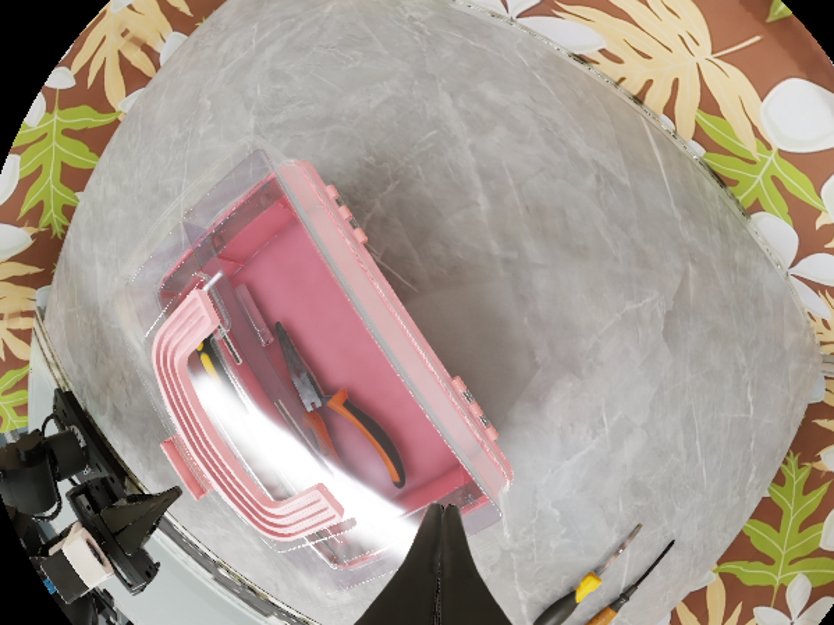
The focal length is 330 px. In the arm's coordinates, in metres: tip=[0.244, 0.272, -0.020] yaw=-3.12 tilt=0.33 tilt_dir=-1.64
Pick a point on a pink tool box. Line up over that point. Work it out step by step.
Pink tool box: pixel (290, 348)
Going straight down, the gripper lands at: (439, 464)
Error right in the image ≈ -0.065 m
Error up in the image ≈ 0.047 m
Image right, in the arm's axes = (cos(yaw), sin(yaw)) = (cos(-3.12), sin(-3.12)) = (-1.000, -0.022)
Image up, in the arm's axes = (-sin(yaw), cos(yaw)) = (0.022, -1.000)
Move = error right * image right + error up * image up = -0.065 * (-1.000, -0.022) + 0.047 * (0.022, -1.000) = (0.066, -0.046) m
Goal = tip + move = (0.244, 0.272) + (0.066, -0.046) = (0.310, 0.226) m
Distance to move = sqrt(0.066^2 + (-0.046)^2) = 0.080 m
Already lined up (within 0.02 m)? 0.080 >= 0.02, so no
